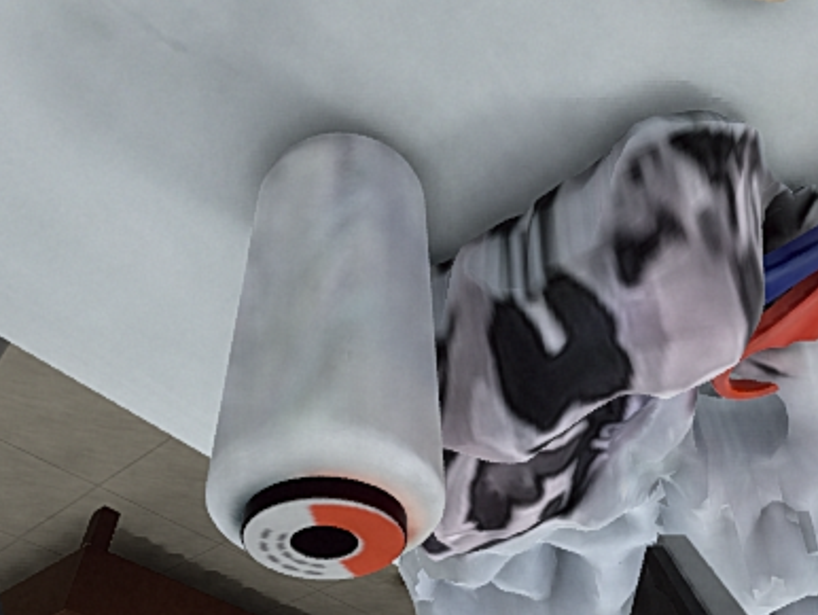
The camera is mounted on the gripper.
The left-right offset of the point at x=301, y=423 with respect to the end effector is 0.3 centimetres left.
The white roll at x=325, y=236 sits 7.2 centimetres from the gripper's fingertips.
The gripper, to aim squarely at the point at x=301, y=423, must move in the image up.
